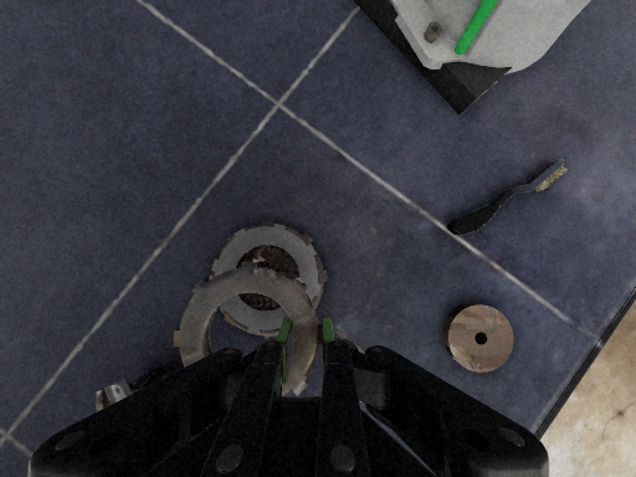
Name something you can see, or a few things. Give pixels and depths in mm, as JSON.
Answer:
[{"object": "small brown metal disc", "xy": [480, 314], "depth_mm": 188}, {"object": "single grey clutch ring", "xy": [309, 263], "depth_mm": 189}, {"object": "black handled wire brush", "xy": [536, 180], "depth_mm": 194}, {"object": "clutch plate", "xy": [218, 287], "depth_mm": 136}]

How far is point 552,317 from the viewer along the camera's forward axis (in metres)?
0.198

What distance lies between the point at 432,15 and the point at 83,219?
0.394m

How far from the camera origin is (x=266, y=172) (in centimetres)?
20.0

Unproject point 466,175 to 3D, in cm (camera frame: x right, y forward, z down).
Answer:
(15.6, 20.3, -6.6)

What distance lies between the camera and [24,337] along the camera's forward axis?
0.189m

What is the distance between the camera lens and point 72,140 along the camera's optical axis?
7.80 inches

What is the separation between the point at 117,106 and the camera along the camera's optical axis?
0.200 m

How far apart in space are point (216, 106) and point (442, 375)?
361mm

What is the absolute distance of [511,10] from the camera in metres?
0.147

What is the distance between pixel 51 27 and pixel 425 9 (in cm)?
38.2

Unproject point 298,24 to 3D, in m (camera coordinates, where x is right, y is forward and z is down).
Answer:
(-0.021, 0.207, -0.230)

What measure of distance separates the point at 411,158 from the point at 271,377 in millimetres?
222

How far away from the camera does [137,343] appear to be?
7.51 inches

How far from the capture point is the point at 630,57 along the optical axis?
8.32 inches
